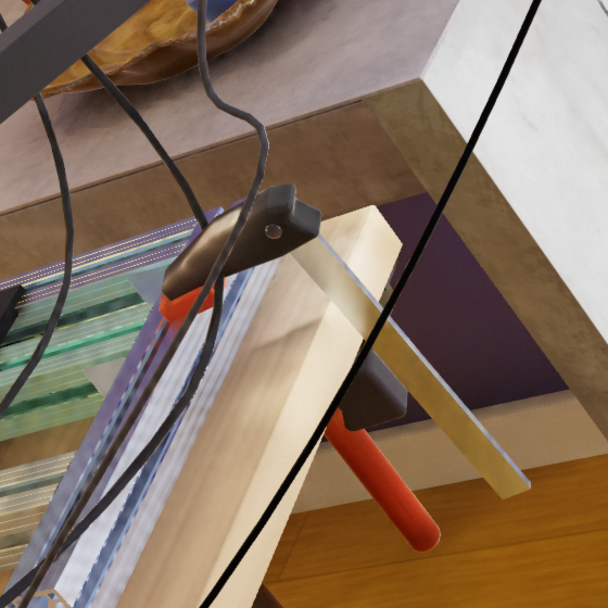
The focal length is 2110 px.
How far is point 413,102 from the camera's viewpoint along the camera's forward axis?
1.345 m

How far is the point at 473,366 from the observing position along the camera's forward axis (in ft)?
7.320

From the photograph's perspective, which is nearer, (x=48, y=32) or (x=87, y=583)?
(x=48, y=32)

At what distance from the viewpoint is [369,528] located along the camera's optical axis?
2.378 m

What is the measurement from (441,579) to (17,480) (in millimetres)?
1195

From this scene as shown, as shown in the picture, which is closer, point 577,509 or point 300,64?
point 300,64

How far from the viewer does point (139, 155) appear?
149.7cm

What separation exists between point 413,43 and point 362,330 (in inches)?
11.79

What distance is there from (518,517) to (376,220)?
1.108 meters

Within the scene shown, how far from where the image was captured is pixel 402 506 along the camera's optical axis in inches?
47.52

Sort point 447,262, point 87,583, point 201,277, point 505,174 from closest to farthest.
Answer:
1. point 87,583
2. point 201,277
3. point 505,174
4. point 447,262

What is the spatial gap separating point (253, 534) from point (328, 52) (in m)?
0.633

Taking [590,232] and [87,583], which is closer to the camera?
[87,583]

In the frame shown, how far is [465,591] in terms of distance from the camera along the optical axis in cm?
219.4

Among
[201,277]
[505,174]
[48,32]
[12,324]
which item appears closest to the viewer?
[48,32]

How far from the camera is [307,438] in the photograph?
1078 millimetres

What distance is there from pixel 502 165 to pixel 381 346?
27.7cm

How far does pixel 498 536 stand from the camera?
222.9 cm

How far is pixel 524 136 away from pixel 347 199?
0.126m

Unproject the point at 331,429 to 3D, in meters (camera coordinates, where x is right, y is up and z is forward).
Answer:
(0.015, -0.070, 1.177)

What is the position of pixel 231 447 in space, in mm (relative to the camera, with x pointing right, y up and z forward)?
(-37, -73, 1069)

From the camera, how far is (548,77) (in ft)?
4.742

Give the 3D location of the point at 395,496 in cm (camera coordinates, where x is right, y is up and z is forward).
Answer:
(5.2, -11.0, 120.3)
